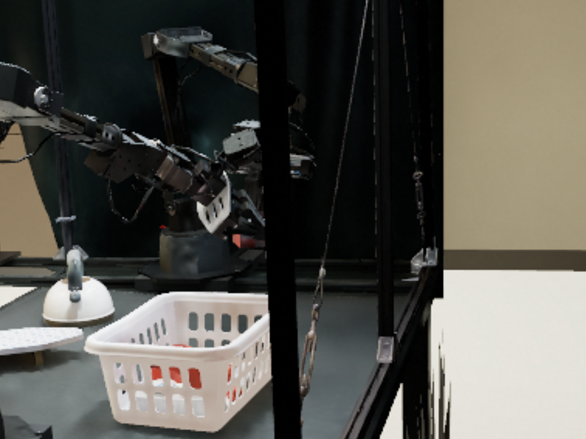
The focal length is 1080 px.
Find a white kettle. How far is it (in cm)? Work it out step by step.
Pixel: (73, 309)
Opposite edges: (49, 289), (106, 289)
Size in the image = 106 - 49 = 57 px
Real size: about 9.8 cm
Depth = focal length * real size / size in the image = 1080 * 9.8 / 57 = 185.7 cm
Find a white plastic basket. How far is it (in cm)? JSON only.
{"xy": [213, 368], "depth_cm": 127.9}
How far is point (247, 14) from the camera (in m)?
2.08
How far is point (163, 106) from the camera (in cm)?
202.9
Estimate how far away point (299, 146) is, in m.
2.09
